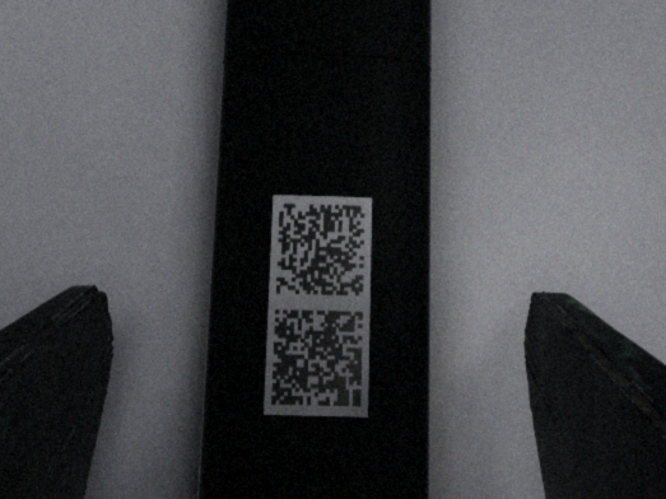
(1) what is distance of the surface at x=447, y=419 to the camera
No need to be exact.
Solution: About 18 cm.
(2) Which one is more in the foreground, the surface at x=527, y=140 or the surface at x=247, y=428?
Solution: The surface at x=247, y=428.
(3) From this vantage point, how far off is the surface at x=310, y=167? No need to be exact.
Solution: About 17 cm.
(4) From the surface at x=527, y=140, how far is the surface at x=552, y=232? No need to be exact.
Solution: About 2 cm.
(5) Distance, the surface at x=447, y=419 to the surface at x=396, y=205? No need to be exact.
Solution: About 4 cm.
